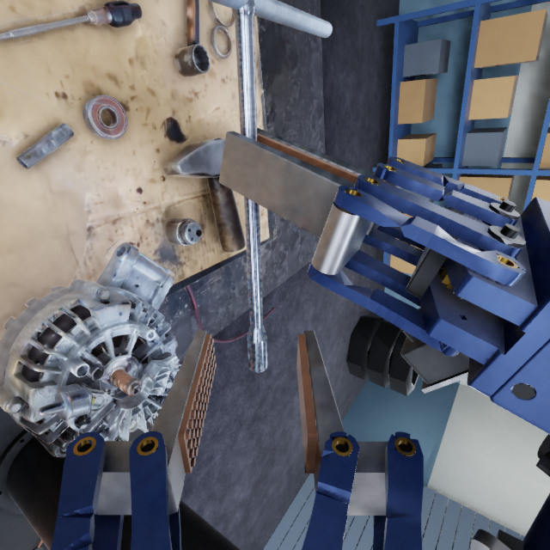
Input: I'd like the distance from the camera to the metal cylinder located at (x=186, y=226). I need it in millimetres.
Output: 417
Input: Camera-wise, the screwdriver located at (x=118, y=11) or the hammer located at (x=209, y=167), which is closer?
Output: screwdriver
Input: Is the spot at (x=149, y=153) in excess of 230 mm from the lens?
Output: yep
